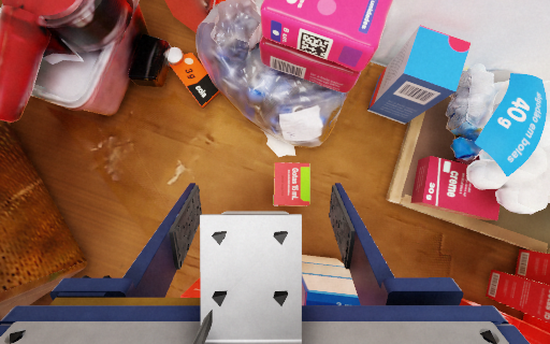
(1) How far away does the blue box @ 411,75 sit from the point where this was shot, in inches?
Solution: 10.1 inches.
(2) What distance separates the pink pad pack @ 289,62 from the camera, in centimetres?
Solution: 24.8 centimetres.
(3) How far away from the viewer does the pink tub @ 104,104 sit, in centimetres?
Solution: 31.6 centimetres.
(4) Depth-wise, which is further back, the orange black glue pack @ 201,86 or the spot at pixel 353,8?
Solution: The orange black glue pack @ 201,86.
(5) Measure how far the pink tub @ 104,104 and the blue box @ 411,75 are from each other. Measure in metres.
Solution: 0.325 metres.
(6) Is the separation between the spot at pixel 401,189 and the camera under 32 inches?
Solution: Yes.
